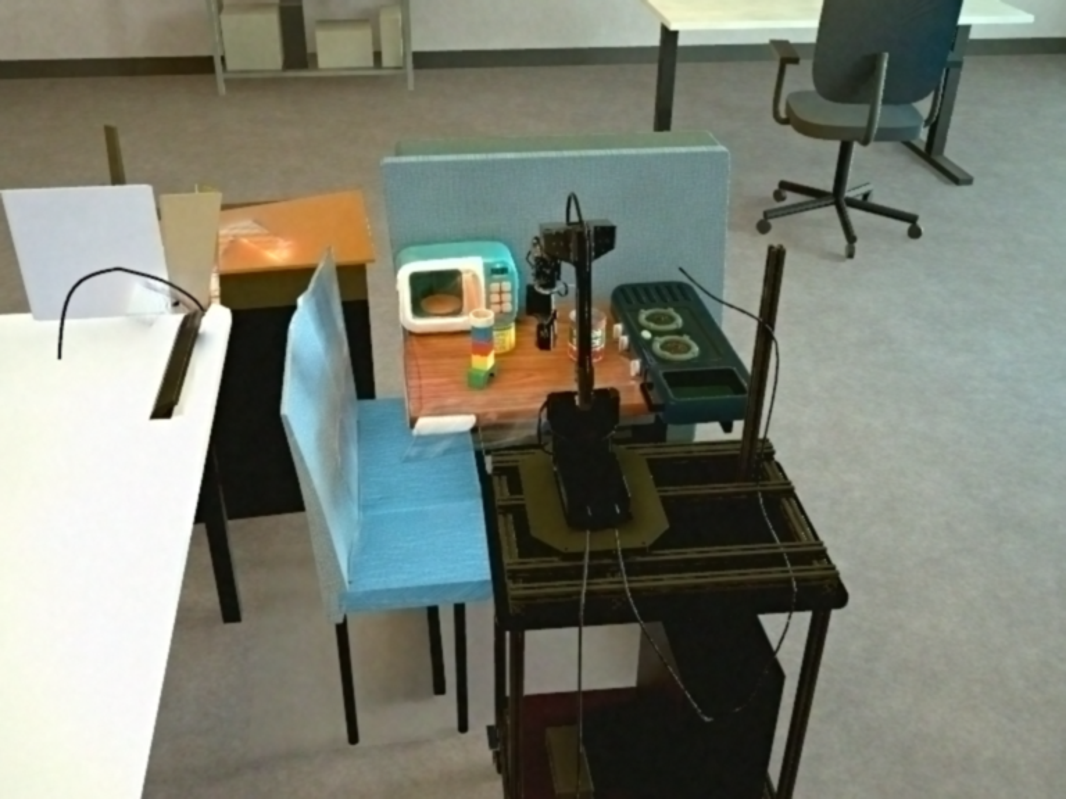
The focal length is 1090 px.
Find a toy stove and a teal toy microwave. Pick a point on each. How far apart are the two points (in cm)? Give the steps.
Toy stove: pixel (691, 371), depth: about 192.0 cm
Teal toy microwave: pixel (467, 269), depth: about 205.6 cm
Offset across the image: about 44.9 cm
Depth offset = 205.6 - 192.0 = 13.6 cm
Distance = sqrt(offset across the image^2 + depth offset^2) = sqrt(44.9^2 + 13.6^2) = 46.9 cm
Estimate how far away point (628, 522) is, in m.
1.574
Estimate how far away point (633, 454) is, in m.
1.723
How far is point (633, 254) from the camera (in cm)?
219.9
